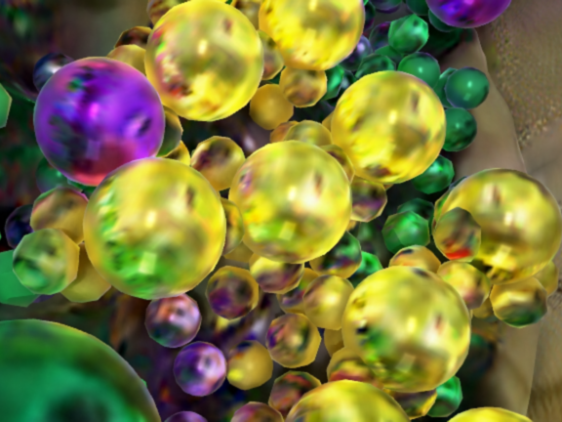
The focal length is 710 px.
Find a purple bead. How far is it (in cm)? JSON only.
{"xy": [71, 130], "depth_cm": 15.0}
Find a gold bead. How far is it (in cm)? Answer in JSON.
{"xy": [393, 318], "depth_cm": 15.5}
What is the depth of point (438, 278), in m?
0.16
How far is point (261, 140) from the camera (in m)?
0.21
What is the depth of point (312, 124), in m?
0.19
